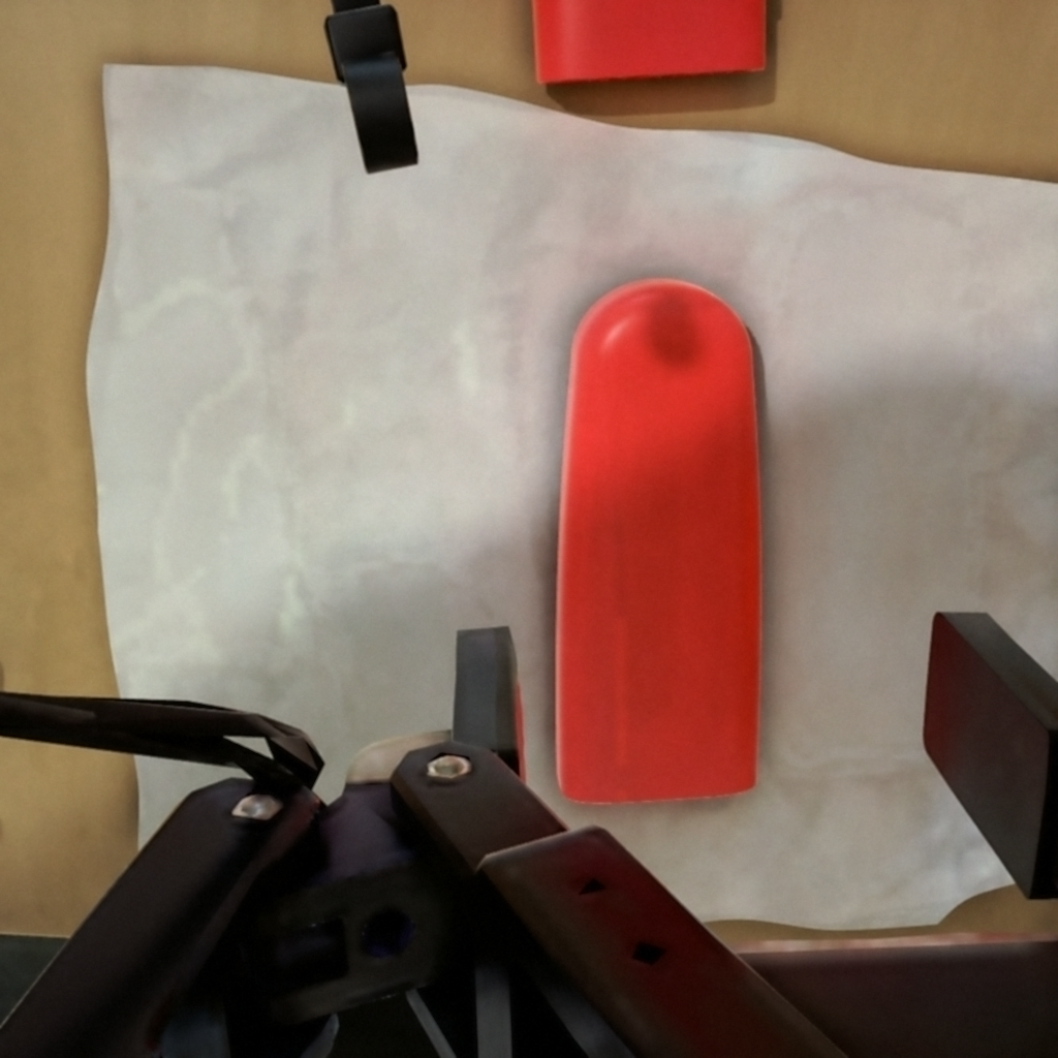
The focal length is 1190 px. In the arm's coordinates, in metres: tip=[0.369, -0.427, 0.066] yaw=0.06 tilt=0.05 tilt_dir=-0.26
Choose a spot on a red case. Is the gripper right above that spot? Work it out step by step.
Red case: at (641, 665)
Where the gripper would land: (640, 534)
Error right in the picture ≈ 0.000 m
Error up in the picture ≈ -0.028 m
Picture right, in the arm's axes = (cos(yaw), sin(yaw)) = (cos(0.06), sin(0.06)) = (0.998, 0.060)
Picture up, in the arm's axes = (-sin(yaw), cos(yaw)) = (-0.060, 0.998)
Move = error right × picture right + error up × picture up = 0.000 × (0.998, 0.060) + (-0.028) × (-0.060, 0.998) = (0.002, -0.028) m
Goal = tip + move = (0.369, -0.427) + (0.002, -0.028) = (0.371, -0.455) m
Distance to move = √(0.002² + (-0.028)²) = 0.028 m
Lined up (within 0.02 m)? 0.028 ≥ 0.02, so no
